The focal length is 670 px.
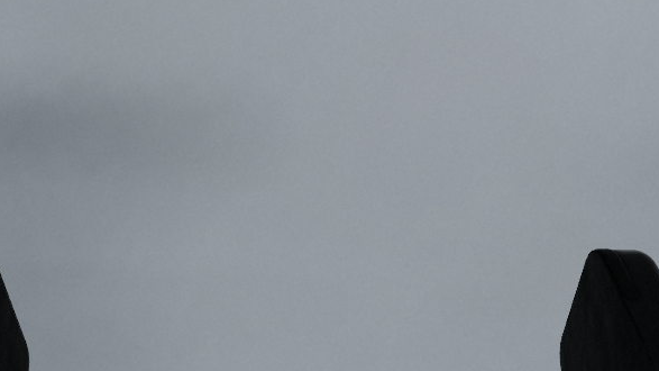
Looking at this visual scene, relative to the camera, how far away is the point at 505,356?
595mm

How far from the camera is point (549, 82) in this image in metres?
0.477

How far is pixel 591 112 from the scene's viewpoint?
49.5 centimetres

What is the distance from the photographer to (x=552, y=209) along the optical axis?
53.0cm

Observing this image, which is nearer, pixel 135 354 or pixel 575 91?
pixel 575 91

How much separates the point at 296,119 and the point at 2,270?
0.230 meters

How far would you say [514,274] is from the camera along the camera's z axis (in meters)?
0.554

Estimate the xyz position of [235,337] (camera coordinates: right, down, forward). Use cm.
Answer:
(-7.4, 12.0, 52.9)

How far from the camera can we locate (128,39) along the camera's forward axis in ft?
1.335

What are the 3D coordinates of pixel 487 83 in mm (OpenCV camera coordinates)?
(111, -71, 468)

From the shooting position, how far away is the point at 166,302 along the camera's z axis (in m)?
0.501

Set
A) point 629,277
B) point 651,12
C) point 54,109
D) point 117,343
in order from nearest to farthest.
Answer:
point 629,277, point 54,109, point 651,12, point 117,343

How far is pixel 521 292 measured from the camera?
56.4cm

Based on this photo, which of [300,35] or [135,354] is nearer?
[300,35]

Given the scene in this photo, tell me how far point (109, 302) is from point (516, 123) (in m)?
0.326

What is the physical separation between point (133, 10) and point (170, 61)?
38 millimetres

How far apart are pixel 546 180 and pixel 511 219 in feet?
0.133

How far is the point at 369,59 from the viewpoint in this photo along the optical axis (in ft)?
1.452

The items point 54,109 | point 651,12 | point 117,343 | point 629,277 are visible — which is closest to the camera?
point 629,277

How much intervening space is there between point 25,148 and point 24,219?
5.3 centimetres

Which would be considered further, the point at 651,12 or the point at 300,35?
the point at 651,12

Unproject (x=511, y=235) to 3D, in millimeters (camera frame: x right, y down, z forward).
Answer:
(144, 40, 534)

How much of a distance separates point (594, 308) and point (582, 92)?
0.442 metres
